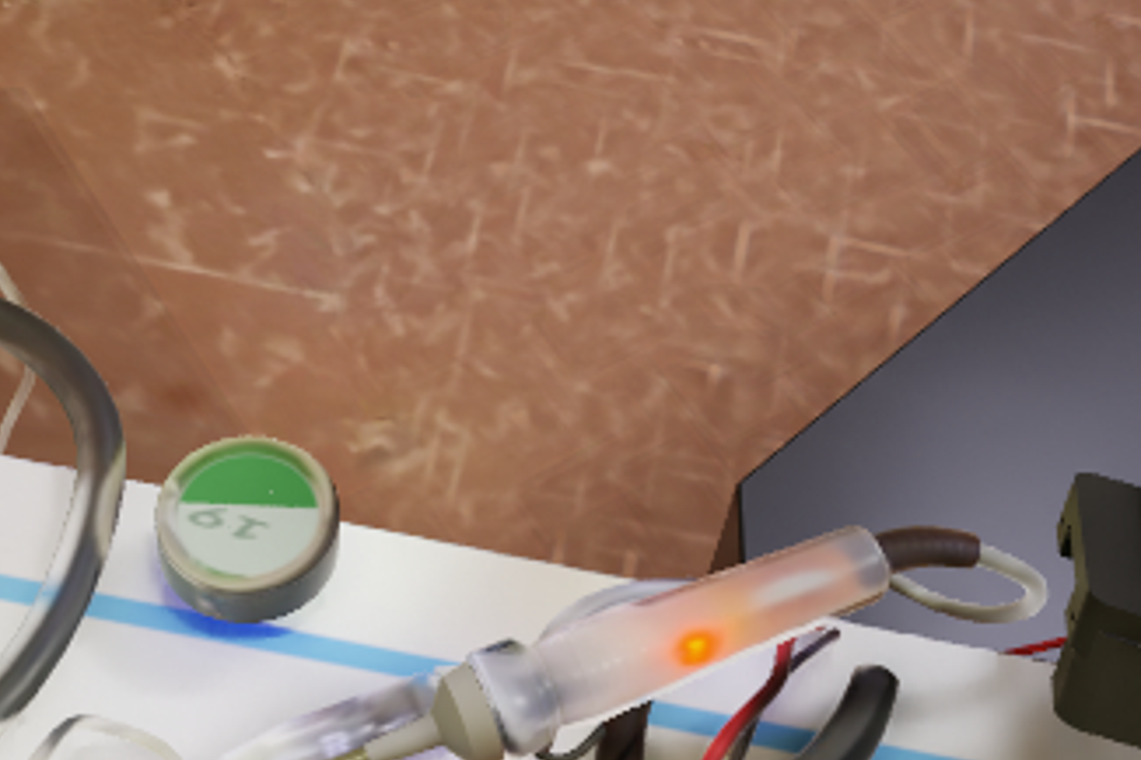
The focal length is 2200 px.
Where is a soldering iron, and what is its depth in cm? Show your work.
Pixel: (810, 586)
Edge pixels: (490, 645), (528, 759)
Span in pixels = √((528 - 490)² + (759 - 645)²) = 120 px
Real span ≈ 2.8 cm
Distance from the camera = focal length · real span / span in pixels = 2200 · 2.8 / 120 = 51.3 cm
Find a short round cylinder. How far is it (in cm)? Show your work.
Pixel: (285, 541)
Edge pixels: (246, 438), (246, 622)
Span in pixels = 622 - 438 = 184 px
Real span ≈ 5.2 cm
Distance from the camera = focal length · real span / span in pixels = 2200 · 5.2 / 184 = 62.2 cm
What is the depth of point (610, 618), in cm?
51.5
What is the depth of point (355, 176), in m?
1.73
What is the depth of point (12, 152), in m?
1.69
